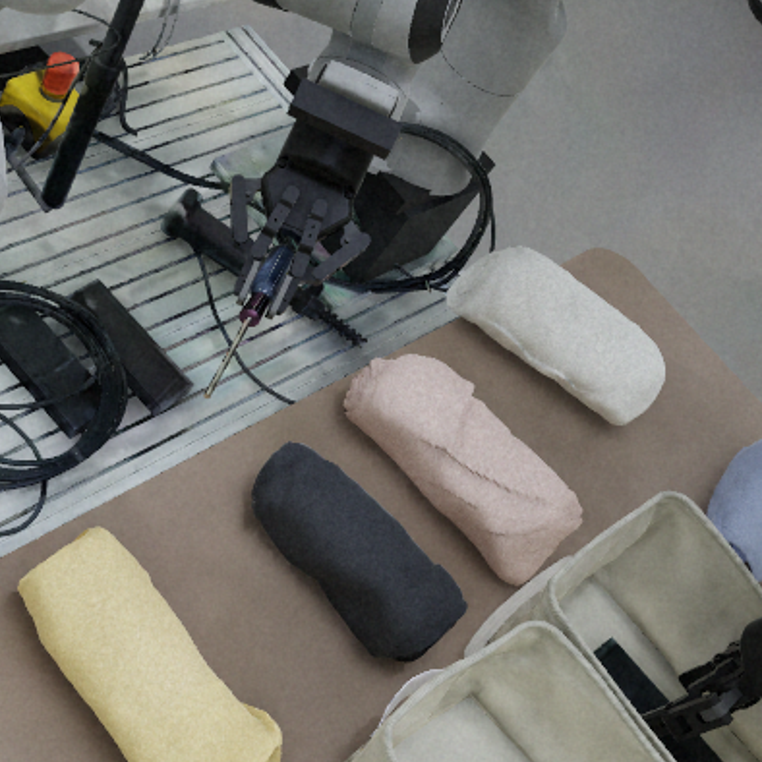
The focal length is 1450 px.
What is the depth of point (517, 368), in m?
1.51
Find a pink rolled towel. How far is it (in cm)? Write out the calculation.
Pixel: (499, 476)
Endpoints: (371, 359), (553, 550)
Apparent size = √((553 − 371)² + (550 − 359)²) = 264 px
Actual size ≈ 23.9 cm
Depth = focal length × actual size ÷ apparent size = 1450 × 23.9 ÷ 264 = 131.3 cm
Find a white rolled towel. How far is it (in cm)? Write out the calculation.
Pixel: (604, 372)
Endpoints: (473, 265), (657, 395)
Apparent size = √((657 − 473)² + (395 − 265)²) = 225 px
Actual size ≈ 23.2 cm
Depth = focal length × actual size ÷ apparent size = 1450 × 23.2 ÷ 225 = 149.5 cm
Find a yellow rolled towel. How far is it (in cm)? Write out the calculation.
Pixel: (180, 720)
Endpoints: (98, 719), (196, 651)
Apparent size = √((196 − 98)² + (719 − 651)²) = 119 px
Actual size ≈ 8.9 cm
Depth = focal length × actual size ÷ apparent size = 1450 × 8.9 ÷ 119 = 108.4 cm
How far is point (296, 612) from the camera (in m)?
1.22
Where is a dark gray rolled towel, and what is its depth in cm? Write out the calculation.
Pixel: (385, 588)
Endpoints: (265, 464), (436, 642)
Apparent size = √((436 − 265)² + (642 − 464)²) = 247 px
Actual size ≈ 20.6 cm
Depth = focal length × actual size ÷ apparent size = 1450 × 20.6 ÷ 247 = 120.9 cm
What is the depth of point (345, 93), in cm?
117.3
